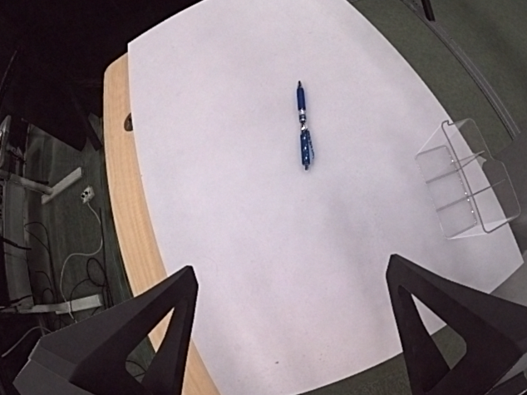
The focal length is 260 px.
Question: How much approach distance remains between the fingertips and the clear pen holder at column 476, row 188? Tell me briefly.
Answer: 0.163 metres or so.

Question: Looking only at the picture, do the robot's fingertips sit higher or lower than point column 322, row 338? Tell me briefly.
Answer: The robot's fingertips are higher in the picture.

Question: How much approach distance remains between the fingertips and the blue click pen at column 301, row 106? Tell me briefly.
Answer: 0.294 metres in the pointing direction.

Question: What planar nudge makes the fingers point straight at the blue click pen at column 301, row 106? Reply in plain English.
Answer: Needs 0.021 metres right and 0.037 metres up to point at the blue click pen at column 301, row 106.

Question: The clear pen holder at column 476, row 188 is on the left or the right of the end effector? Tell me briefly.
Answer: Right, that's it.

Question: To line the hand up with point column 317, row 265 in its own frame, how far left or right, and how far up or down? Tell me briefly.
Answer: Move the gripper 0.037 metres right and 0.142 metres down.

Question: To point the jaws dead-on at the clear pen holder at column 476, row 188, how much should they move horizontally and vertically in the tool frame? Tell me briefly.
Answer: The gripper should go 0.250 metres right and 0.039 metres down.

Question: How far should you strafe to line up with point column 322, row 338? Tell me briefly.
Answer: For point column 322, row 338: 0.044 metres right.

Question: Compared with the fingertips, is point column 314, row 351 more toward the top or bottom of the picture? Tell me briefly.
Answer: Point column 314, row 351 is nearer the bottom of the picture than the fingertips.

